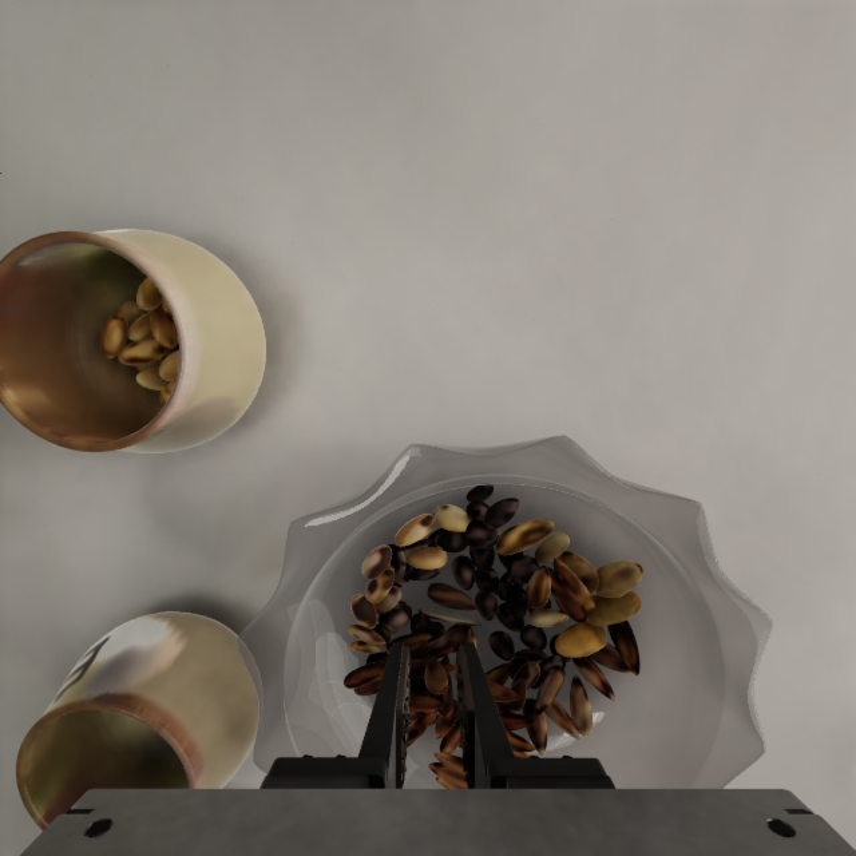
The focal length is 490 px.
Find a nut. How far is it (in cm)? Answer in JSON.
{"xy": [119, 332], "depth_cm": 18.4}
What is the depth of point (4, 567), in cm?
22.9
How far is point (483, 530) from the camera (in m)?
0.20
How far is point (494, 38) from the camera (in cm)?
18.3
